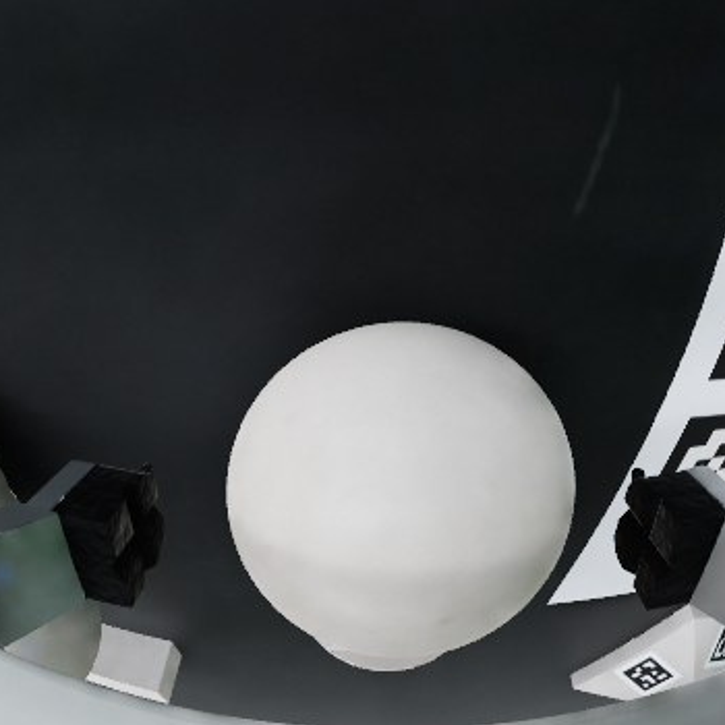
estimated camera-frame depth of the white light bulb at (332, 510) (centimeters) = 6
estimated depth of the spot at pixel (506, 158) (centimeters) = 8
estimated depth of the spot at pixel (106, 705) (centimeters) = 3
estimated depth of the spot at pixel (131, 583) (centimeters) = 7
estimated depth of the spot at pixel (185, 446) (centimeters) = 13
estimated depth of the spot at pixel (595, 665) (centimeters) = 23
